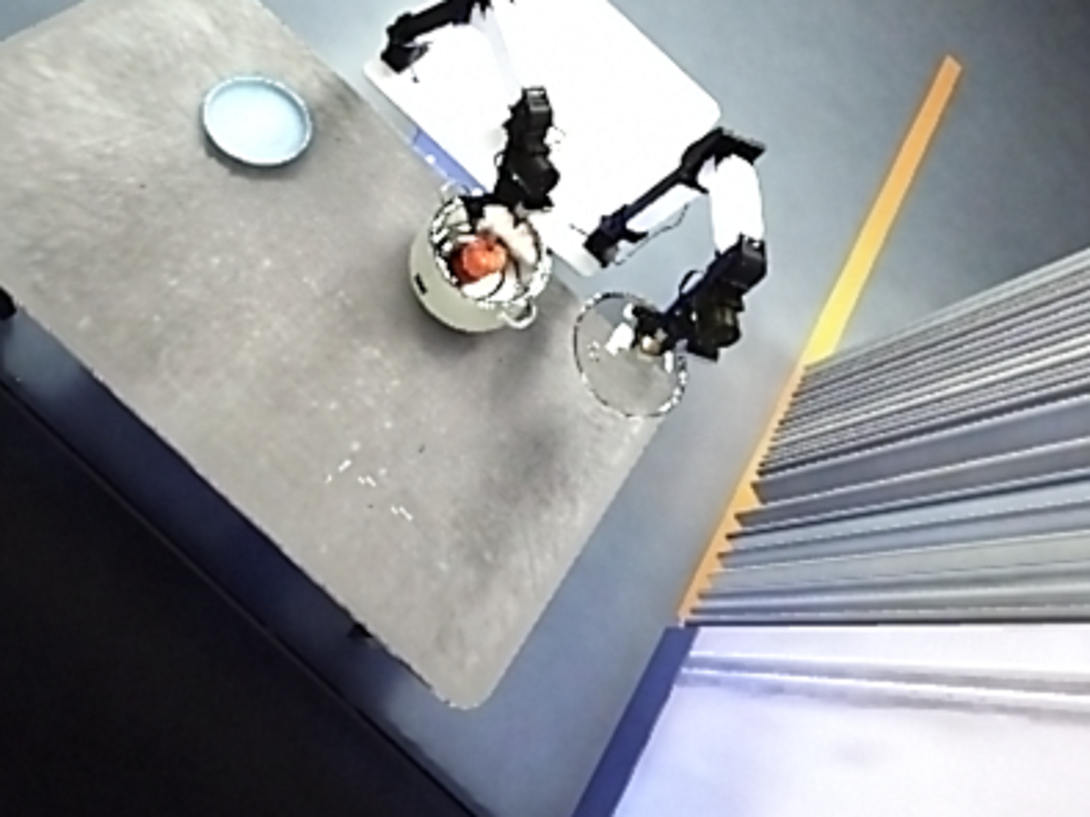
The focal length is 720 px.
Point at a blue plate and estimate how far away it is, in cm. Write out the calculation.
Pixel: (252, 122)
Opposite edges: (204, 121), (309, 121)
Size in the image = 309 − 204 = 105 px
Real size ≈ 19.6 cm
Distance = focal length × real size ÷ size in the image = 720 × 19.6 ÷ 105 = 134.4 cm
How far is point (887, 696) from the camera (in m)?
1.408
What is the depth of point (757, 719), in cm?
163.3
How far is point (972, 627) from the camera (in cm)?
137.0
